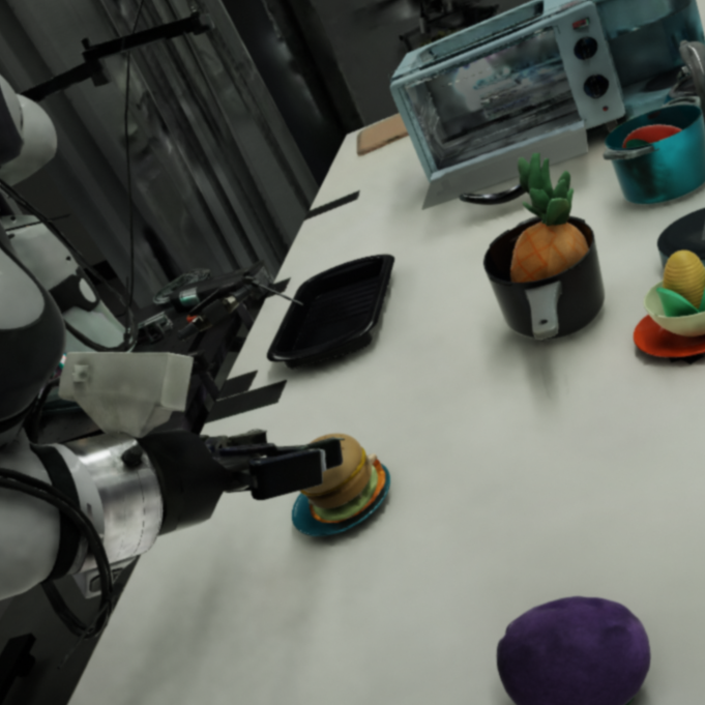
how far is it the surface at <435, 105> to the teal pot at <637, 173>
A. 1.09m B. 0.54m
=> B. 0.54m
Next: the surface at <435, 105> or the black saucepan at <564, 298>, which is closer to the camera?
A. the black saucepan at <564, 298> B. the surface at <435, 105>
=> A. the black saucepan at <564, 298>
In this image, is the surface at <43, 646> over 0.9m away from the camera?
A. Yes B. No
=> A. Yes
Based on this photo, what's the distance between the surface at <43, 646> and the light brown cutting board at <385, 128>?
A. 3.15m B. 1.57m C. 0.78m
=> B. 1.57m
How far is the black baking pan at <346, 315> from me, looking through this camera?
A. 1.12m B. 0.70m C. 1.78m
=> A. 1.12m
Compute the depth of the light brown cutting board at <385, 128> in camera coordinates.
A. 1.88m B. 0.93m
=> A. 1.88m
Taking depth into account, what's the distance between the black saucepan at <564, 298> and the pineapple plushie at <548, 254>?
A. 0.08m B. 0.05m
=> B. 0.05m
What is the depth value of the purple toy at <583, 655>?
A. 0.45m B. 0.05m C. 0.10m D. 0.21m
=> A. 0.45m
